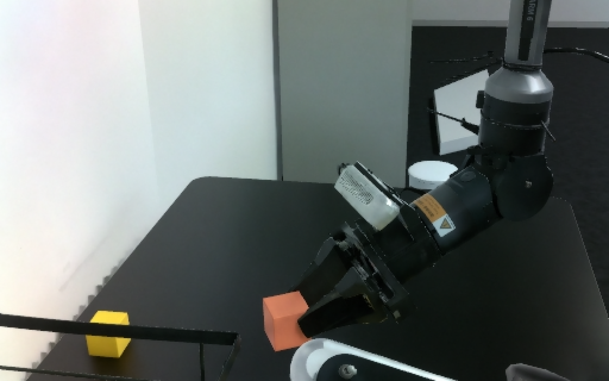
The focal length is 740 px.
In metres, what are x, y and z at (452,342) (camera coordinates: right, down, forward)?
(0.160, 0.164, 0.796)

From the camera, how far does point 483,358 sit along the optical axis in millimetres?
768

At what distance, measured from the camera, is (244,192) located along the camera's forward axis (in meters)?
1.169

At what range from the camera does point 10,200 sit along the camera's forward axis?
2.822 feet

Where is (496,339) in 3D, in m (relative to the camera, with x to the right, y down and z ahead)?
(0.209, 0.162, 0.798)

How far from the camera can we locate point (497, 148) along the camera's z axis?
64.0 cm

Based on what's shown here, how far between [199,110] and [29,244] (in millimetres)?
791

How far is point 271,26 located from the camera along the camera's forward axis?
2521 millimetres

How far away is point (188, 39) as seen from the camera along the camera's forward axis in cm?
155.0

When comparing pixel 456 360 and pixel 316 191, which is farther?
pixel 316 191

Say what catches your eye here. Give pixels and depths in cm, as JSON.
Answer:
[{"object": "orange cube", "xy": [286, 331], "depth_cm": 64.5}, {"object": "black dish rack", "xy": [64, 324], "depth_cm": 62.1}]

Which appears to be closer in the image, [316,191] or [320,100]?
[316,191]

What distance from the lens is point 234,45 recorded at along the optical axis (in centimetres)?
197.9

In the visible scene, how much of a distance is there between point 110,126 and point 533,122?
2.374 ft

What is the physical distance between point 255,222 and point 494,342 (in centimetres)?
40.9

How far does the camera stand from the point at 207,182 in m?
1.206

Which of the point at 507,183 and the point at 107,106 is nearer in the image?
the point at 507,183

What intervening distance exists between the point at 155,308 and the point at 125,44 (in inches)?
20.35
